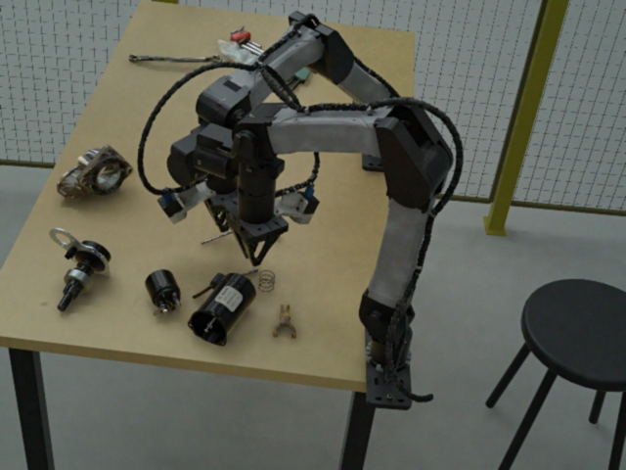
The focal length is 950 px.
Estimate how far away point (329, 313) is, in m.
1.609
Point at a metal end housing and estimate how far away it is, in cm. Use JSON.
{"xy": [112, 163], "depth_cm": 176.2}
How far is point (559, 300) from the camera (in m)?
2.119
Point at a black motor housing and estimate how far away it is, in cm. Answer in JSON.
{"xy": [216, 325], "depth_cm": 153.6}
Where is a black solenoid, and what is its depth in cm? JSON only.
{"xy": [163, 294], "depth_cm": 154.9}
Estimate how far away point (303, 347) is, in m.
1.544
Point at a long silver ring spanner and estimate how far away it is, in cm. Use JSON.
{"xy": [190, 60], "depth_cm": 216.9}
